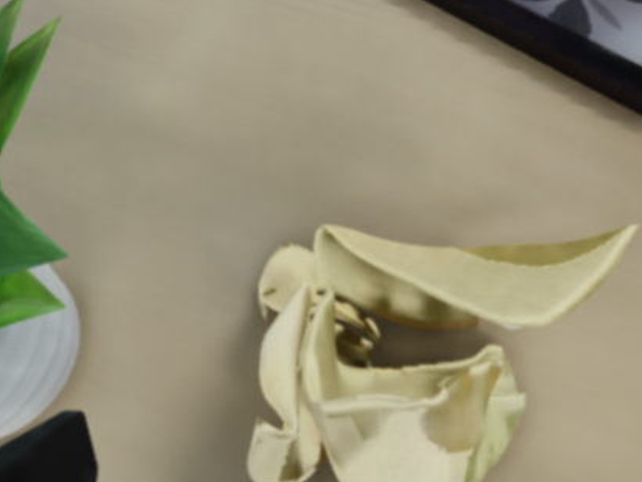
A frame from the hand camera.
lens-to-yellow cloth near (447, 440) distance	18.7 cm
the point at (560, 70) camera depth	31.7 cm
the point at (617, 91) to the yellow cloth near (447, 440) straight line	20.6 cm
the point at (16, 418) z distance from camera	25.9 cm
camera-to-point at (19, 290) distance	19.1 cm
